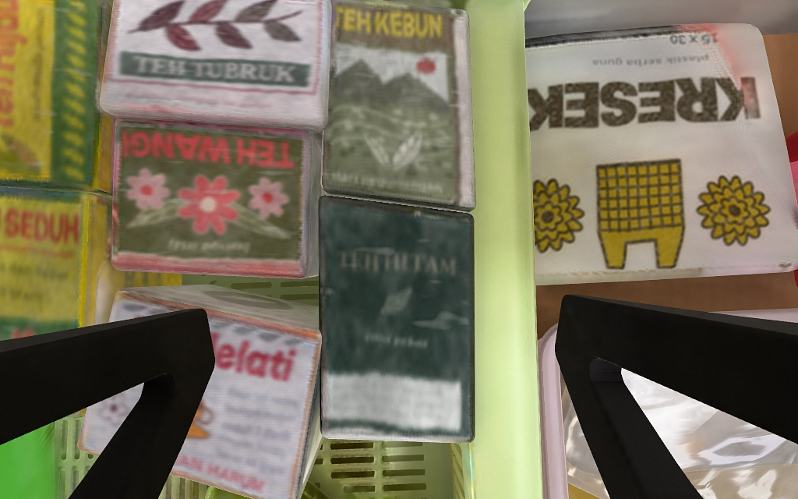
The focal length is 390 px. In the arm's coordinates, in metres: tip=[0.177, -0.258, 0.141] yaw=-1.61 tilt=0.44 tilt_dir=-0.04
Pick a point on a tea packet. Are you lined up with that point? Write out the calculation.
Tea packet: at (393, 347)
Where the gripper would land: (388, 316)
Offset right in the picture: about 0.001 m
Offset up in the picture: about -0.010 m
Picture right, in the arm's axes = (cos(yaw), sin(yaw)) = (cos(-1.61), sin(-1.61)) = (-0.039, -0.999)
Picture up, in the arm's axes = (-sin(yaw), cos(yaw)) = (0.999, -0.039)
Move = offset right * picture right + offset up * picture up = 0.001 * (-0.039, -0.999) + (-0.010) * (0.999, -0.039) = (-0.010, -0.001) m
Target = tip + move = (0.177, -0.258) + (-0.010, -0.001) = (0.167, -0.259) m
Distance to move = sqrt((-0.010)^2 + (-0.001)^2) = 0.010 m
Lined up (within 0.02 m)? 0.010 < 0.02, so yes
